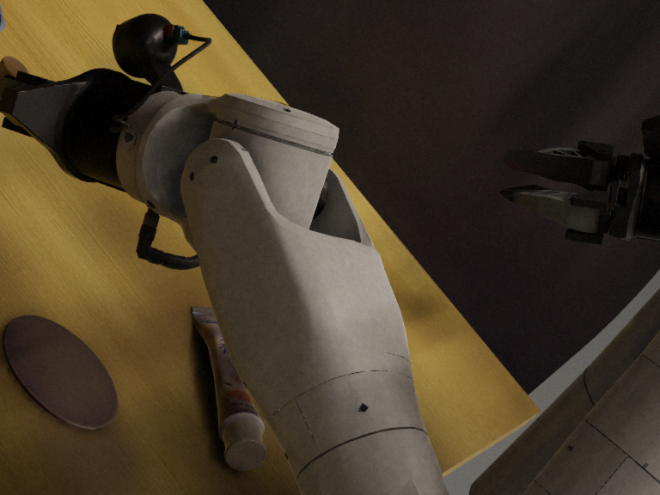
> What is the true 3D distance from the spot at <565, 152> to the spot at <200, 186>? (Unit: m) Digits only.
0.73
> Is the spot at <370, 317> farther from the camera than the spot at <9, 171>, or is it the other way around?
spot at <9, 171>
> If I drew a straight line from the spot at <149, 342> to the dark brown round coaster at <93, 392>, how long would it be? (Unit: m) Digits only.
0.12
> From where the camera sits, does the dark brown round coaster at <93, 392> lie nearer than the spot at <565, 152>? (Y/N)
Y
